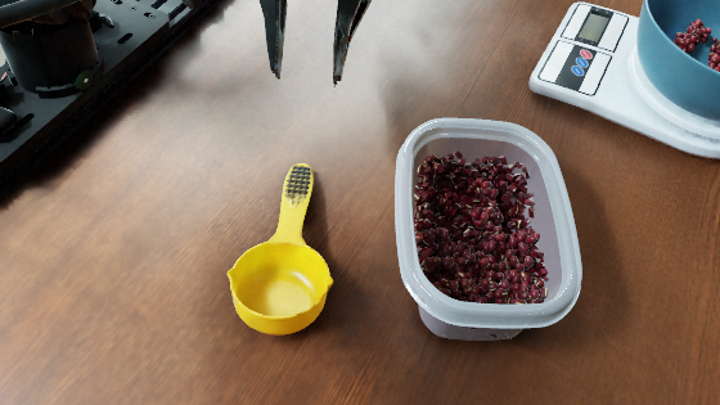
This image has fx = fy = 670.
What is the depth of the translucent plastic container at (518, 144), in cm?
47.7
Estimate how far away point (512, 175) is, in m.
0.51
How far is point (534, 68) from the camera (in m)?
0.66
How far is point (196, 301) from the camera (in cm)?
45.5
